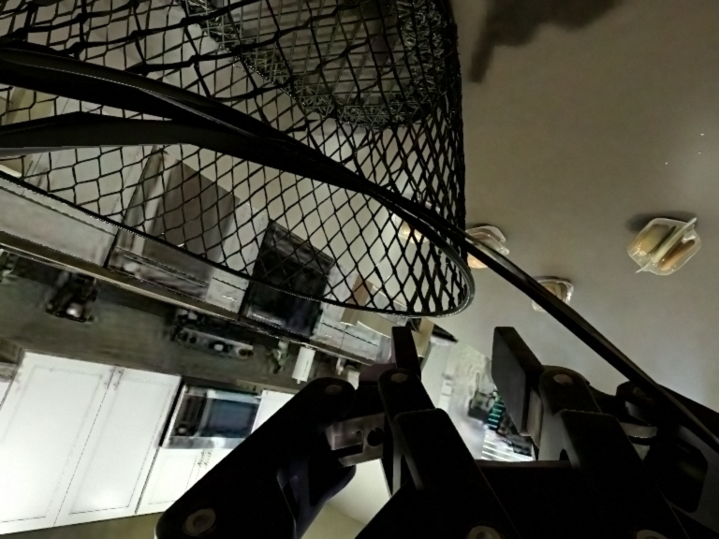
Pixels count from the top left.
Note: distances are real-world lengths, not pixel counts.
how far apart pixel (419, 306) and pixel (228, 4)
70.8 cm.
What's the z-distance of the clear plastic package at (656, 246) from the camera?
26.7 cm.
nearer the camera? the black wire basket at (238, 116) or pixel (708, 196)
The black wire basket at (238, 116).
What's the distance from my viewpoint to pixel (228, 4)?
9.8 cm.
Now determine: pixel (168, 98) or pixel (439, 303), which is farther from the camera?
Pixel (439, 303).
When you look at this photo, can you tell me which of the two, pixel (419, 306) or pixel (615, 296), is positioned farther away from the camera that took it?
Pixel (419, 306).
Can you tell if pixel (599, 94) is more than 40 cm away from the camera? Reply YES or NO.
NO.
